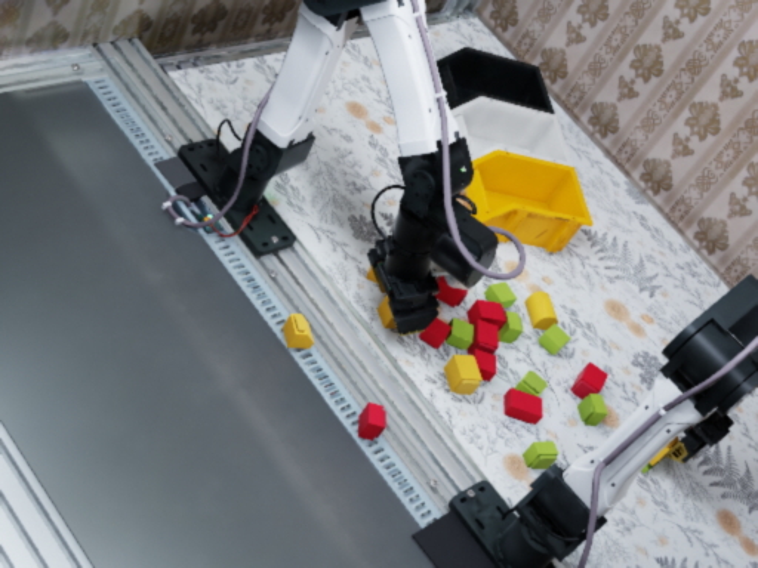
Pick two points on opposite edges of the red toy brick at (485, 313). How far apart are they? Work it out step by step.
Actual size ≈ 5.2 cm
Endpoints: (469, 310), (506, 318)
Apparent size = √((506 − 469)² + (318 − 310)²) = 38 px
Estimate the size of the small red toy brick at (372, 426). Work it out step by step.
Actual size ≈ 4.6 cm
Endpoints: (372, 402), (372, 440)
Apparent size = 440 − 402 = 38 px
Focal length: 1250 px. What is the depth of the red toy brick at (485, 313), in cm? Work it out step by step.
Depth = focal length × actual size / apparent size = 1250 × 5.2 / 38 = 171.1 cm
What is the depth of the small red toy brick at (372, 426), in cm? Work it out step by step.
Depth = focal length × actual size / apparent size = 1250 × 4.6 / 38 = 151.3 cm
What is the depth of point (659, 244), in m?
2.055
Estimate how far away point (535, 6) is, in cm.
223.9
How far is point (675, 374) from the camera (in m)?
1.296
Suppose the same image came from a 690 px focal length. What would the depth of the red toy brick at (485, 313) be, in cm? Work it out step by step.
Depth = focal length × actual size / apparent size = 690 × 5.2 / 38 = 94.4 cm
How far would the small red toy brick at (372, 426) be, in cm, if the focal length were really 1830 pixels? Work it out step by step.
Depth = focal length × actual size / apparent size = 1830 × 4.6 / 38 = 221.5 cm
